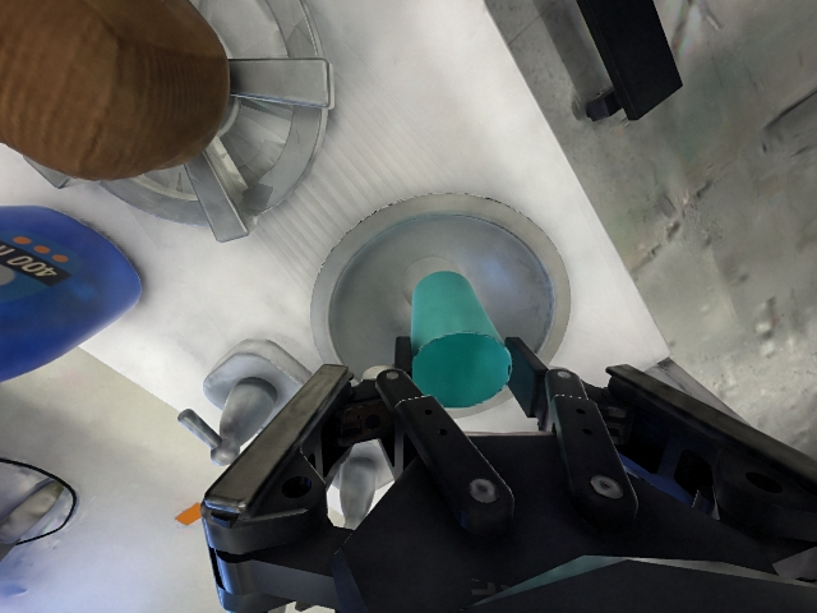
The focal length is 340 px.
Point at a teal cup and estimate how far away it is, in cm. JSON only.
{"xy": [472, 345], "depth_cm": 19.7}
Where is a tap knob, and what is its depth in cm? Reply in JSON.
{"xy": [258, 396], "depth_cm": 20.5}
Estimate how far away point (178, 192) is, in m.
0.176
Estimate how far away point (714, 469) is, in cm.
8.7
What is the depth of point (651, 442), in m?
0.114
